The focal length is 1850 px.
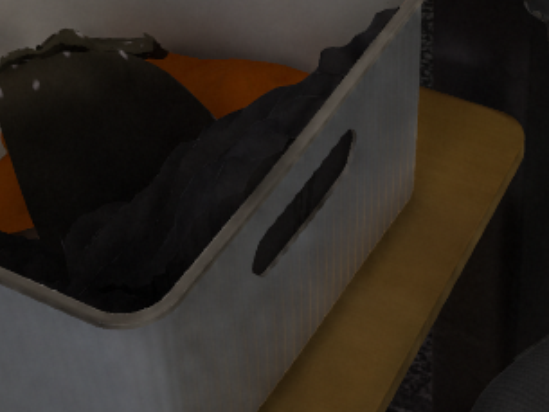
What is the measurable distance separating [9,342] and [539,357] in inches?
10.12

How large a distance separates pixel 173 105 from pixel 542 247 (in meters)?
0.54

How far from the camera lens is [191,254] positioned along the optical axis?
0.90 m

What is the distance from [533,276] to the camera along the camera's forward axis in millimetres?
1487

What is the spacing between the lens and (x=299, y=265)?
955mm

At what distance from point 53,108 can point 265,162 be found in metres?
0.19

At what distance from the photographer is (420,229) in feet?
3.54

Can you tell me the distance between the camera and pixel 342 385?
1003mm

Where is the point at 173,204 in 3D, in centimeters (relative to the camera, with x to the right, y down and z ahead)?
(-5.1, -0.1, 94.5)

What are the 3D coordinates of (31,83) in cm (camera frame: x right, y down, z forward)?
(-13.3, -6.7, 101.4)

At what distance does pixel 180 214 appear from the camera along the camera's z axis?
892mm

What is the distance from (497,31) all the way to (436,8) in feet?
0.16

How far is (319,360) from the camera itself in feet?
3.33

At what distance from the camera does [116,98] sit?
101.9 centimetres

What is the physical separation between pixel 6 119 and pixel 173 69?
13.9 centimetres

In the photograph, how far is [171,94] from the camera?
3.353ft

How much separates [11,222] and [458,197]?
0.861 feet

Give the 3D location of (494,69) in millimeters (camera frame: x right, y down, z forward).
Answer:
(156, -97, 1309)
